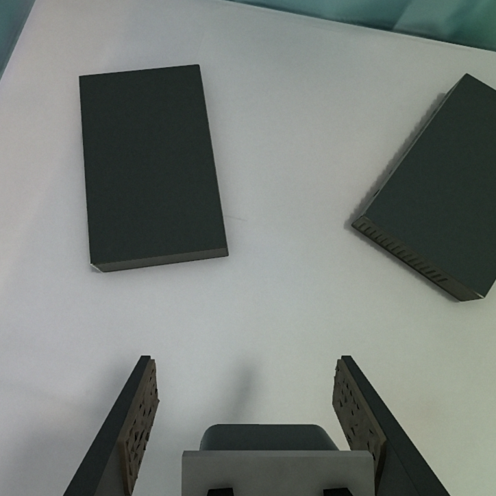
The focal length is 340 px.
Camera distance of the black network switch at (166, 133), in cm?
25.9
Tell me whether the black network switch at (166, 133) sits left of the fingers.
yep
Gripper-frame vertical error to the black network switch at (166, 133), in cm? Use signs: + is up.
11.3
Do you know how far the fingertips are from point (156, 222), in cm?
13.9
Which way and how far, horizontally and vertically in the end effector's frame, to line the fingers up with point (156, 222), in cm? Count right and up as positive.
-6.0, 5.0
